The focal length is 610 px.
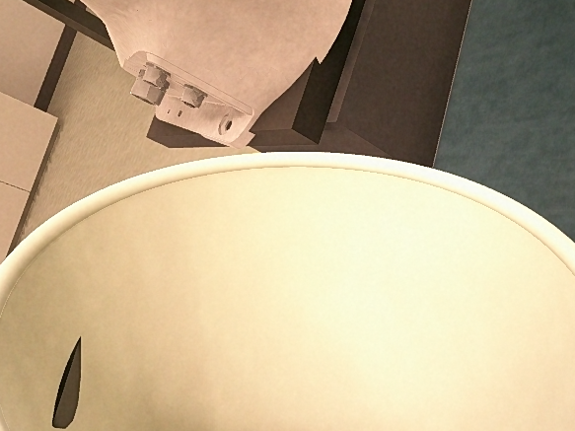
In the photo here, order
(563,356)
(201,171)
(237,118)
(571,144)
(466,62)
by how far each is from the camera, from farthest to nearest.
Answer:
(237,118), (466,62), (571,144), (201,171), (563,356)

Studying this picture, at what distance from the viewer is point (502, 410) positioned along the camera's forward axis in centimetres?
9.3

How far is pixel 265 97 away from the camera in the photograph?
1.272ft

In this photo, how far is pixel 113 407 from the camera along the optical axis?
0.331 ft

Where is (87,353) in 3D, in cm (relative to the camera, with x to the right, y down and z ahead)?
(-3.1, 2.1, 9.4)

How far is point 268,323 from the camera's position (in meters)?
0.118

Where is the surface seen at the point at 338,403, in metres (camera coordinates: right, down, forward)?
(0.010, 0.038, 0.124)

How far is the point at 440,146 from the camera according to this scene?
301 millimetres

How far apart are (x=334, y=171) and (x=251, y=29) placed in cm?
27.5

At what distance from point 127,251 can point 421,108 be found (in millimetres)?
353

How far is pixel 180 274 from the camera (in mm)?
107

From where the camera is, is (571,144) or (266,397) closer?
(266,397)

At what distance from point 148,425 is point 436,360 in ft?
0.173

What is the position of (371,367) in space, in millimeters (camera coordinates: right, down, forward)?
(16, 29, 118)

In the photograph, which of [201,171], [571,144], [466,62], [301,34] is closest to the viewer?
[201,171]

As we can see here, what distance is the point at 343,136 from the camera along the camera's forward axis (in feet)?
1.304

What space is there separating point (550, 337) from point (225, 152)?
1948mm

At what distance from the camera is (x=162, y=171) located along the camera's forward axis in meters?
0.100

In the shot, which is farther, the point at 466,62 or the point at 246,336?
the point at 466,62

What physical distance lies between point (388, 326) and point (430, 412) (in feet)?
0.057

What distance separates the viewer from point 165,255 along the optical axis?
4.09 inches

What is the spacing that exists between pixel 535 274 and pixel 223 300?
0.180 feet

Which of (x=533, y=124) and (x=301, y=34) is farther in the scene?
(x=301, y=34)
